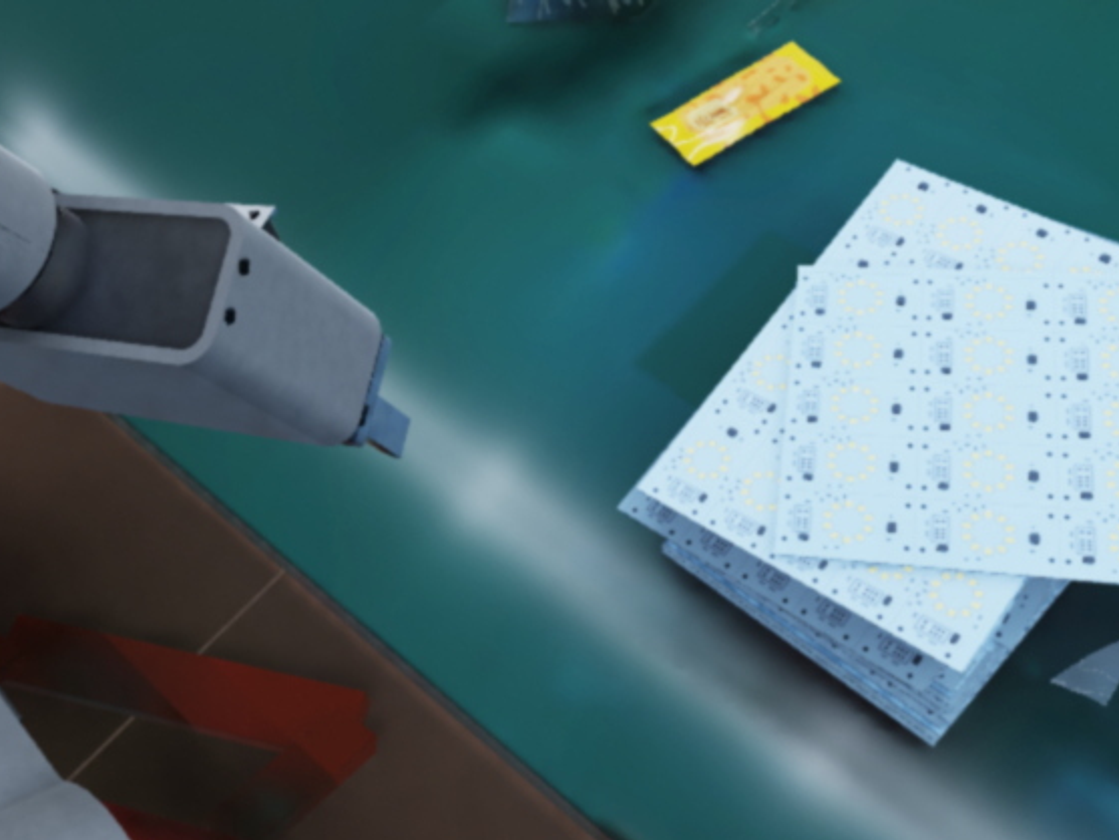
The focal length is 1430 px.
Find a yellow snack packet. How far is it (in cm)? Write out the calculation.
Location: (730, 123)
Endpoints: (673, 144), (817, 60)
Size in the image = sqrt((817 - 673)^2 + (144 - 60)^2) = 167 px
True size ≈ 11.2 cm
Distance from the camera = focal length * true size / size in the image = 1430 * 11.2 / 167 = 95.9 cm
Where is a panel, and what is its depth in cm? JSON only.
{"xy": [949, 400], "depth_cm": 67.4}
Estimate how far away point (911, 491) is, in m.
0.654
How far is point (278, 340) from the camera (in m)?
0.404
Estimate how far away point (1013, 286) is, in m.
0.699
